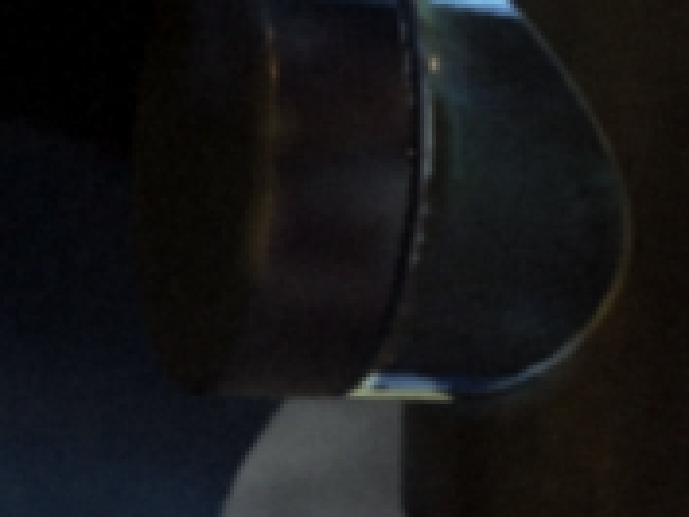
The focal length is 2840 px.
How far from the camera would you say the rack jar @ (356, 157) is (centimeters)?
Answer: 23.7 cm
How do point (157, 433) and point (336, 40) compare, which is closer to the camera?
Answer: Point (336, 40)
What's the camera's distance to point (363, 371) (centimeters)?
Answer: 25.0 cm
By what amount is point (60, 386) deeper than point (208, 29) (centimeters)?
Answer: 10.7 cm
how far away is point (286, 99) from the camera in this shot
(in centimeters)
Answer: 23.5 cm
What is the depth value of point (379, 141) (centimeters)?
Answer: 23.8 cm
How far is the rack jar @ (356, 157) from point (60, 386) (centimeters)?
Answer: 12.9 cm
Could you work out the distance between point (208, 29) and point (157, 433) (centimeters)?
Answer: 10.6 cm
